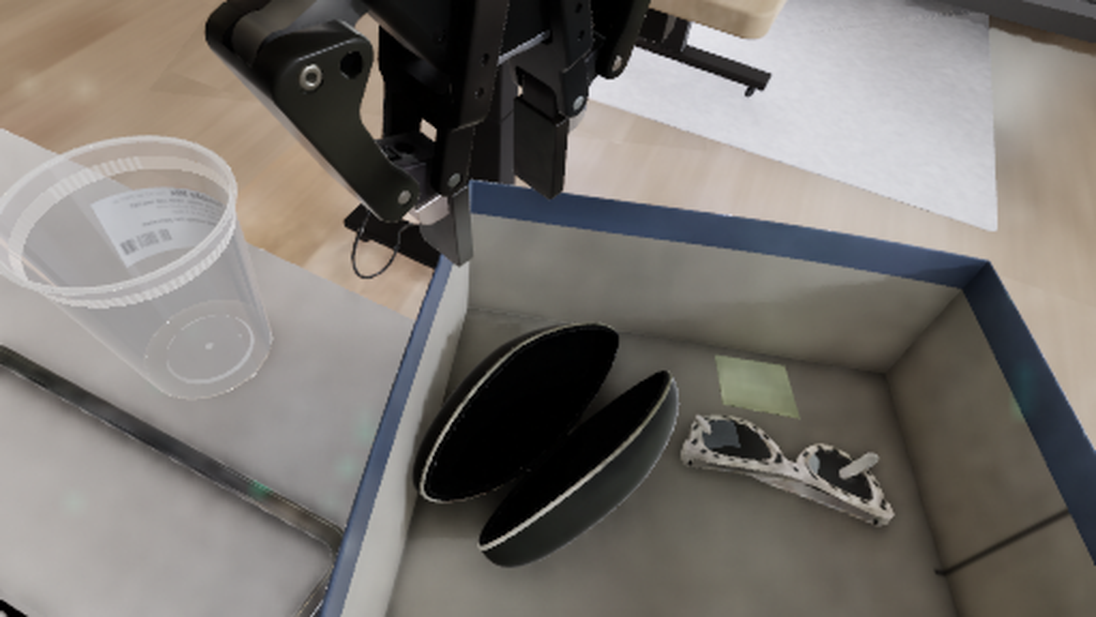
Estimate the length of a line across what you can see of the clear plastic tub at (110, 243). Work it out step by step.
Actual size ≈ 14.9 cm
Edges: (97, 141), (156, 387)
Apparent size = √((156 - 97)² + (387 - 141)²) = 253 px
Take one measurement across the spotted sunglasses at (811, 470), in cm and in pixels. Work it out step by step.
Actual size ≈ 11.6 cm
Edges: (689, 431), (881, 492)
Apparent size = √((881 - 689)² + (492 - 431)²) = 201 px
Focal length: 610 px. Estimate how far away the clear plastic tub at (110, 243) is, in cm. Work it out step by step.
Depth = focal length · actual size / apparent size = 610 · 14.9 / 253 = 35.9 cm
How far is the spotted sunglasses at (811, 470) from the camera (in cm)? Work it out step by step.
Depth = focal length · actual size / apparent size = 610 · 11.6 / 201 = 35.2 cm
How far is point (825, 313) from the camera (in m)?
0.39
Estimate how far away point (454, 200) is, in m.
0.19
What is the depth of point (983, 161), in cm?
161.4
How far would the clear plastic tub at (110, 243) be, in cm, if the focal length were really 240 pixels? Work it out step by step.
Depth = focal length · actual size / apparent size = 240 · 14.9 / 253 = 14.1 cm
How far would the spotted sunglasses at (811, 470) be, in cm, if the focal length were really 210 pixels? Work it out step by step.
Depth = focal length · actual size / apparent size = 210 · 11.6 / 201 = 12.1 cm
